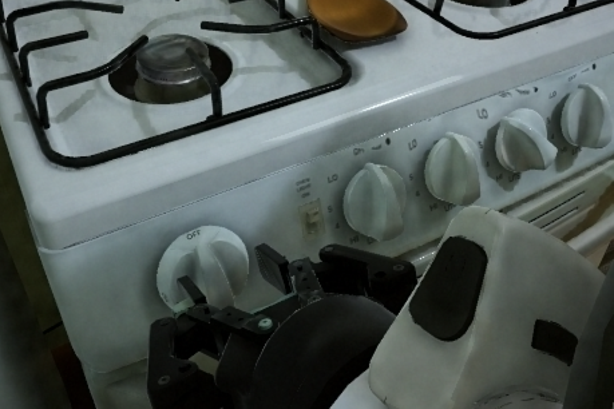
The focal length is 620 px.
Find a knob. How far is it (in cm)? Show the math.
Position in the image: (377, 218)
Opposite edges: (371, 236), (377, 164)
Apparent span = √((377 − 371)² + (236 − 164)²) = 72 px
Real span ≈ 5.1 cm
Depth = focal length × real span / apparent span = 620 × 5.1 / 72 = 43.9 cm
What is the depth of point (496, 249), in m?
0.181
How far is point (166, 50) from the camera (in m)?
0.510
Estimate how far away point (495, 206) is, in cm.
50.5
